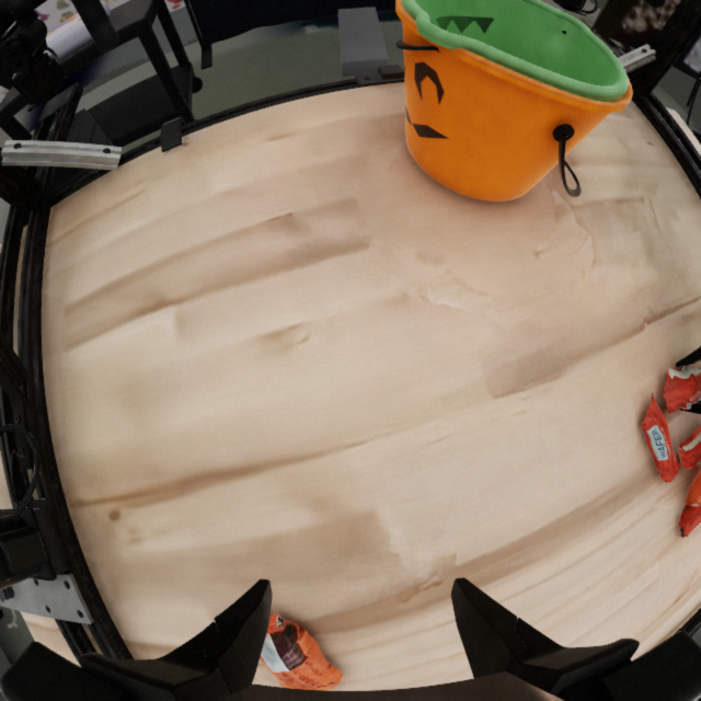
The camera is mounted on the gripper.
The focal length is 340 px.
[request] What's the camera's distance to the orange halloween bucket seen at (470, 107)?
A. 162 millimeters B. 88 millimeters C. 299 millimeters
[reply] A
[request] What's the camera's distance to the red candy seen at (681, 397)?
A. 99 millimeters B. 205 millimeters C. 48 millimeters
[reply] B
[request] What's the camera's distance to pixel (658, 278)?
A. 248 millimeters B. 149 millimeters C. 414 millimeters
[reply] A
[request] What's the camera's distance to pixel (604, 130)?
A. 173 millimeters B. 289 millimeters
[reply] B
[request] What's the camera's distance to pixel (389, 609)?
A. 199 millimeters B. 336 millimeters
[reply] A
